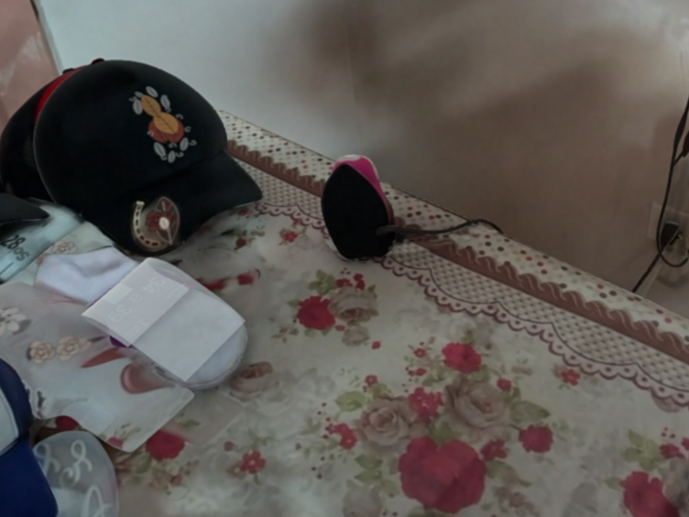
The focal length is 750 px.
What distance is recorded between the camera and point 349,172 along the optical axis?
2.303ft

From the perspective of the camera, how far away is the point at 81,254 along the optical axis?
74.2 centimetres

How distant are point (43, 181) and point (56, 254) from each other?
0.108 metres

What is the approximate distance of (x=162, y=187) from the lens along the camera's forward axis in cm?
77.2

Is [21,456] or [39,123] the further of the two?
[39,123]

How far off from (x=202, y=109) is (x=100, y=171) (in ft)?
0.450

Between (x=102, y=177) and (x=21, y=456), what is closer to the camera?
(x=21, y=456)

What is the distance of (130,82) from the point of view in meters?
0.762

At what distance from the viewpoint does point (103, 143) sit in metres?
0.754

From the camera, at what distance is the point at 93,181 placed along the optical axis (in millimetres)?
776

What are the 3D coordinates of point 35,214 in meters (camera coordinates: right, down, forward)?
(-0.308, -0.046, 0.753)

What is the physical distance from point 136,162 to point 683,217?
772 millimetres

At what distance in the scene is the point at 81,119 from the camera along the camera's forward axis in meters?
0.754

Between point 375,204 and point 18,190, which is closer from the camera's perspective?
point 375,204

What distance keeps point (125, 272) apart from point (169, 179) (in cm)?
11.4

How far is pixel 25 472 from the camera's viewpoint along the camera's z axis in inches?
22.05

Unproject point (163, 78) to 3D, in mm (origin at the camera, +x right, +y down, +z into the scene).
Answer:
(-197, -197, 802)
